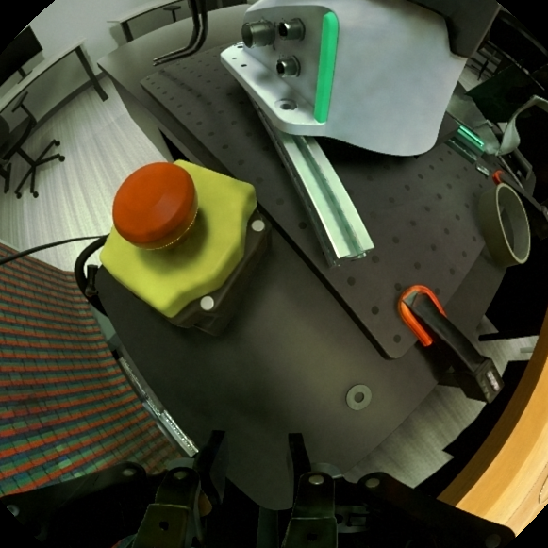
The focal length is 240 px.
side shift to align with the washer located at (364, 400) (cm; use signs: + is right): 7
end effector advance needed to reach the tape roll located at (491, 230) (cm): 3
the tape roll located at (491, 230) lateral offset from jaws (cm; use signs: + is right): 20
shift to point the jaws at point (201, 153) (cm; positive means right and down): -6, -22
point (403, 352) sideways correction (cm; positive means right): 10
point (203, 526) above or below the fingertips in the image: below
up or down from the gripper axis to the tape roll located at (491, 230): up
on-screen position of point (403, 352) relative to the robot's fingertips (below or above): above
